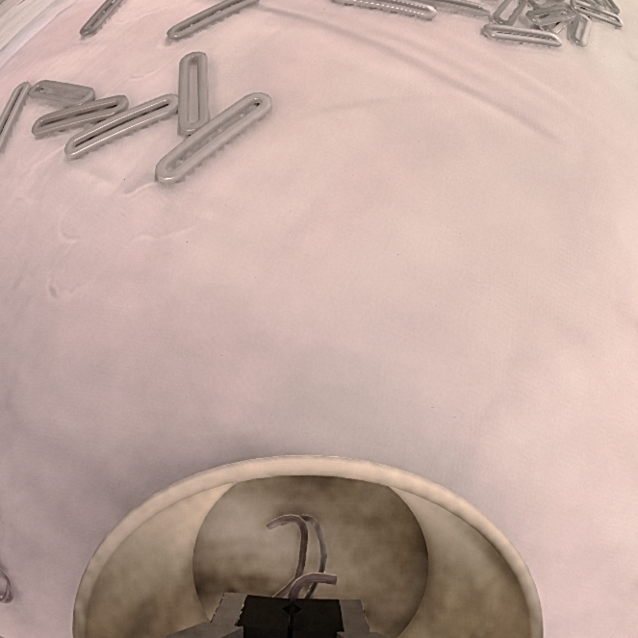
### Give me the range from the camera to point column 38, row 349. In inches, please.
About 5.2 inches

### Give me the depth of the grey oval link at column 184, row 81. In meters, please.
About 0.158 meters

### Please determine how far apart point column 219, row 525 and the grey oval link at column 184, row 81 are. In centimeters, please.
About 18.9 centimeters

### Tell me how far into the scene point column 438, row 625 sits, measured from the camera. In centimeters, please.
About 8.8 centimeters

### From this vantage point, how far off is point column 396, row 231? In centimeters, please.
About 14.3 centimeters

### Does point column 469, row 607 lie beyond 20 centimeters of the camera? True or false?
False

